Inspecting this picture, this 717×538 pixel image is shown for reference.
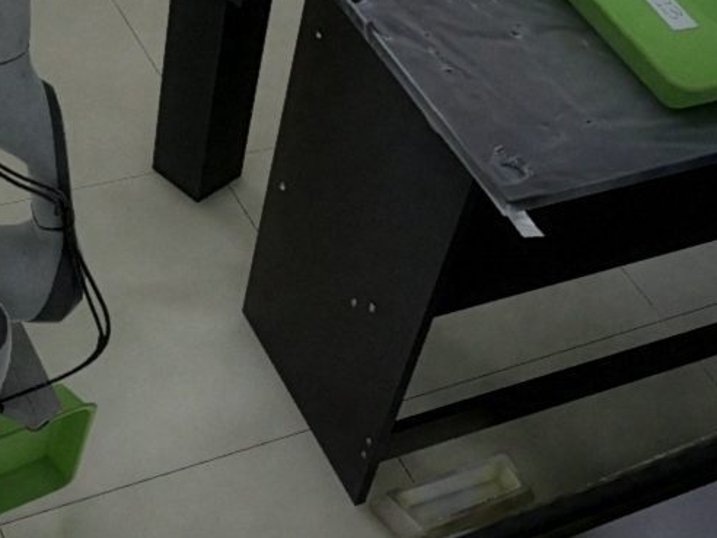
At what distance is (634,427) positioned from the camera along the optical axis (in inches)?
84.13

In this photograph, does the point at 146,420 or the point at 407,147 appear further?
the point at 146,420

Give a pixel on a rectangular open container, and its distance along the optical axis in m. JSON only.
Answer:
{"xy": [410, 512], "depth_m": 1.889}

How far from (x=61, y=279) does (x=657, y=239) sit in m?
1.006

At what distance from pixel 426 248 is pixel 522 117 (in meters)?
0.217

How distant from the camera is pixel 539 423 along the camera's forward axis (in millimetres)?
2102

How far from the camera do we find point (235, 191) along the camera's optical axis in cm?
233.0

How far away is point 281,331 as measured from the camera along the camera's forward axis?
2.006 meters

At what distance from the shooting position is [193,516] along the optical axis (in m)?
1.848

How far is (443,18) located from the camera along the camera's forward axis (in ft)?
5.037

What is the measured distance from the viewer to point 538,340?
222.9cm

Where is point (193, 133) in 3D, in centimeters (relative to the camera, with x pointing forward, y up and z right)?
(220.1, 22.6, -27.7)

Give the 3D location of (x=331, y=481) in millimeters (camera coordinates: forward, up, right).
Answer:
(1940, -318, -40)

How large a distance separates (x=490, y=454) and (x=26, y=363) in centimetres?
90.6

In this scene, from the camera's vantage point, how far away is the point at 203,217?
226.9cm

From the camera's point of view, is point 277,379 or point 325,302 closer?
point 325,302

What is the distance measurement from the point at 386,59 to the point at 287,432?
28.13 inches

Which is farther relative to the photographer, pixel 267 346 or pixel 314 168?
pixel 267 346
